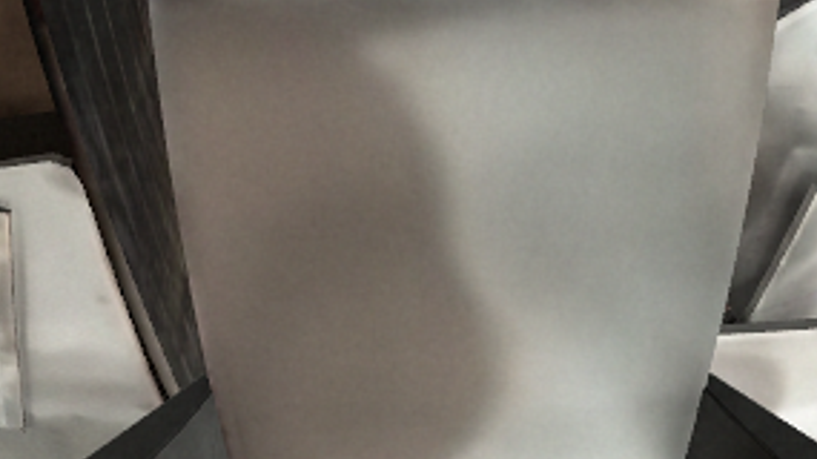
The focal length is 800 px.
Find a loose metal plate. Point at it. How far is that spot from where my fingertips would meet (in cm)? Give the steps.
Where the fingertips would meet: pixel (457, 411), depth ≈ 10.5 cm
Loose metal plate: pixel (474, 262), depth ≈ 8.6 cm
Forward = object depth - fingertip depth = 8.6 - 10.5 = -1.9 cm
Right of the fingertips ≈ 0.1 cm
Down from the fingertips ≈ -2.4 cm
Straight-line distance = √(forward² + right² + down²) = √((-1.9)² + 0.1² + (-2.4)²) = 3.1 cm
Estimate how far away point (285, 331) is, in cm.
9.0
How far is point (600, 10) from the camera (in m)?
0.074
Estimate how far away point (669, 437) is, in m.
0.097
